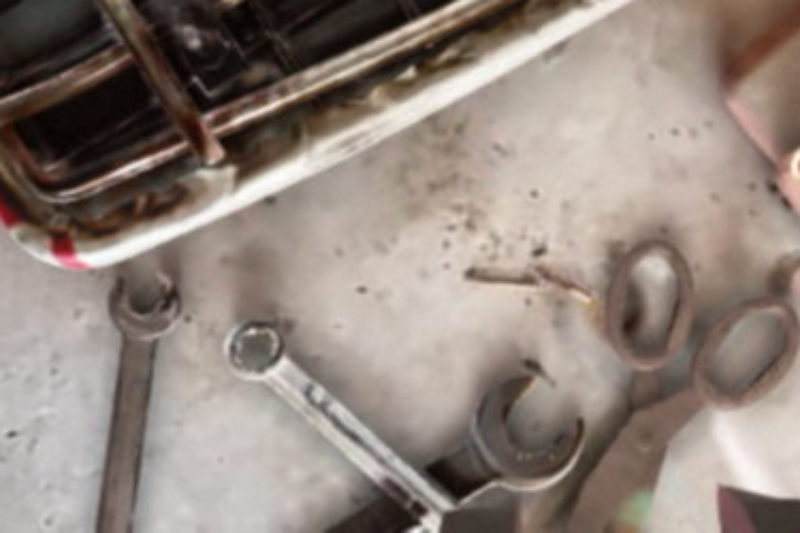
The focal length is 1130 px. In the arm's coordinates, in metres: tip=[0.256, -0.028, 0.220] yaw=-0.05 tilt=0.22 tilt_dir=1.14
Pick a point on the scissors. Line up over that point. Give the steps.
Scissors: at (634, 450)
Spot straight below the gripper: (562, 459)
Offset right in the image ~ 0.023 m
Offset up in the image ~ 0.002 m
Image right, in the arm's axes = (cos(yaw), sin(yaw)) = (cos(-0.05), sin(-0.05)) = (0.999, -0.050)
Image up, in the arm's axes = (-sin(yaw), cos(yaw)) = (0.050, 0.999)
Move = offset right * image right + offset up * image up = 0.023 * (0.999, -0.050) + 0.002 * (0.050, 0.999) = (0.023, 0.001) m
New position = tip + move = (0.256, -0.028) + (0.023, 0.001) = (0.279, -0.027) m
Distance to move = sqrt(0.023**2 + 0.001**2) = 0.023 m
Already lined up (within 0.02 m)? 0.023 >= 0.02, so no
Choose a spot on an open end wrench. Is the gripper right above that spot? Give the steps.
Open end wrench: at (487, 440)
Spot straight below the gripper: (562, 459)
Offset right in the image ~ -0.022 m
Offset up in the image ~ 0.007 m
Image right, in the arm's axes = (cos(yaw), sin(yaw)) = (cos(-0.05), sin(-0.05)) = (0.999, -0.050)
Image up, in the arm's axes = (-sin(yaw), cos(yaw)) = (0.050, 0.999)
Move = offset right * image right + offset up * image up = -0.022 * (0.999, -0.050) + 0.007 * (0.050, 0.999) = (-0.022, 0.008) m
New position = tip + move = (0.256, -0.028) + (-0.022, 0.008) = (0.234, -0.020) m
Distance to move = sqrt((-0.022)**2 + 0.008**2) = 0.023 m
Lined up (within 0.02 m)? 0.023 >= 0.02, so no
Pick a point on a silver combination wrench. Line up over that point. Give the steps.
Silver combination wrench: at (274, 376)
Spot straight below the gripper: (562, 459)
Offset right in the image ~ -0.086 m
Offset up in the image ~ 0.028 m
Image right, in the arm's axes = (cos(yaw), sin(yaw)) = (cos(-0.05), sin(-0.05)) = (0.999, -0.050)
Image up, in the arm's axes = (-sin(yaw), cos(yaw)) = (0.050, 0.999)
Move = offset right * image right + offset up * image up = -0.086 * (0.999, -0.050) + 0.028 * (0.050, 0.999) = (-0.085, 0.032) m
New position = tip + move = (0.256, -0.028) + (-0.085, 0.032) = (0.171, 0.004) m
Distance to move = sqrt((-0.085)**2 + 0.032**2) = 0.091 m
Already lined up (within 0.02 m)? 0.091 >= 0.02, so no
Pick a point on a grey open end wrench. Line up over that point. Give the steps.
Grey open end wrench: at (148, 331)
Spot straight below the gripper: (562, 459)
Offset right in the image ~ -0.125 m
Offset up in the image ~ 0.043 m
Image right, in the arm's axes = (cos(yaw), sin(yaw)) = (cos(-0.05), sin(-0.05)) = (0.999, -0.050)
Image up, in the arm's axes = (-sin(yaw), cos(yaw)) = (0.050, 0.999)
Move = offset right * image right + offset up * image up = -0.125 * (0.999, -0.050) + 0.043 * (0.050, 0.999) = (-0.123, 0.049) m
New position = tip + move = (0.256, -0.028) + (-0.123, 0.049) = (0.133, 0.021) m
Distance to move = sqrt((-0.123)**2 + 0.049**2) = 0.132 m
Already lined up (within 0.02 m)? 0.132 >= 0.02, so no
